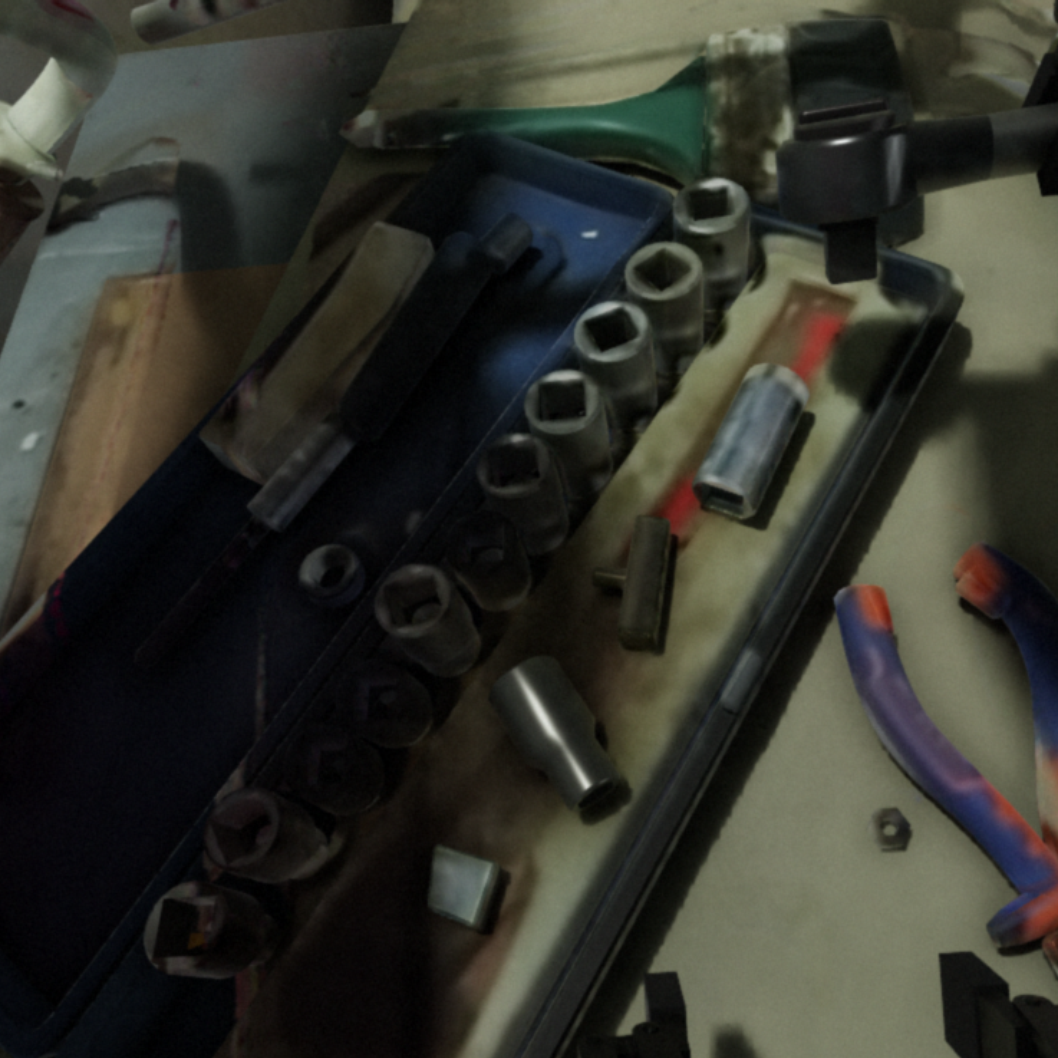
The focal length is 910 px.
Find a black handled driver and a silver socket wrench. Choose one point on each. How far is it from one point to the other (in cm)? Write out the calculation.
Black handled driver: at (287, 490), depth ≈ 29.2 cm
Silver socket wrench: at (818, 181), depth ≈ 22.1 cm
Offset in the image plane ≈ 17.0 cm
Depth offset = 29.2 − 22.1 = 7.1 cm
Total distance = √(offset in the image plane² + depth offset²) = √(17.0² + 7.1²) = 18.4 cm
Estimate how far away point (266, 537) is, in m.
0.30
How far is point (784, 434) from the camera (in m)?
0.27
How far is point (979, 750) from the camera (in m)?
0.26
